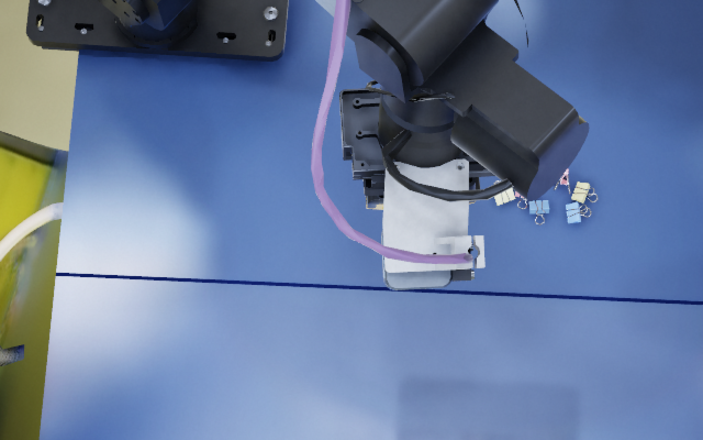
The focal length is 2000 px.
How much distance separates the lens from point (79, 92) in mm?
1553

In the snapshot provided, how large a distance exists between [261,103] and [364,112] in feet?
0.96

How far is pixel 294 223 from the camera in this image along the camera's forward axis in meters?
1.52

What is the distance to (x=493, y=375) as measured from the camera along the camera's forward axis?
148.4cm

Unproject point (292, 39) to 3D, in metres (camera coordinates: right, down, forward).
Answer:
(-0.046, -0.141, 1.564)

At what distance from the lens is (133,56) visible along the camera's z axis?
5.121ft

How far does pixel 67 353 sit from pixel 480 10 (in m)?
0.52

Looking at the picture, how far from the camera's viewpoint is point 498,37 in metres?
1.14

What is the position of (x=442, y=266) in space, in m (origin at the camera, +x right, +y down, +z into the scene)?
(0.055, 0.028, 1.222)

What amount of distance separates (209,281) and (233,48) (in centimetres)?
18.1

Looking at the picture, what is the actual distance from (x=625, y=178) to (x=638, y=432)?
0.642 ft

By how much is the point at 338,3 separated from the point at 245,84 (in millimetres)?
475

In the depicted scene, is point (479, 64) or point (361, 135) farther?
point (361, 135)

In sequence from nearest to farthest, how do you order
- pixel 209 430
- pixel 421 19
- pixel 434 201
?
pixel 421 19 < pixel 434 201 < pixel 209 430

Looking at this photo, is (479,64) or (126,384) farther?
(126,384)

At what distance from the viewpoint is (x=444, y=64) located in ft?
3.74

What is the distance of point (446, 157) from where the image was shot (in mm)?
1240

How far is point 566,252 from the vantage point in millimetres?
1511

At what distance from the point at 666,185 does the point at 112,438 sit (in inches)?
18.03

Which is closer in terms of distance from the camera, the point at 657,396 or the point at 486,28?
the point at 486,28

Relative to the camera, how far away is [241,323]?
1.50m

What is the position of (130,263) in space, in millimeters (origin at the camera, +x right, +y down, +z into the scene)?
(-167, 33, 1512)

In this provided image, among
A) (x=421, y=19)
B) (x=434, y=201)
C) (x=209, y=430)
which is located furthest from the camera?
(x=209, y=430)
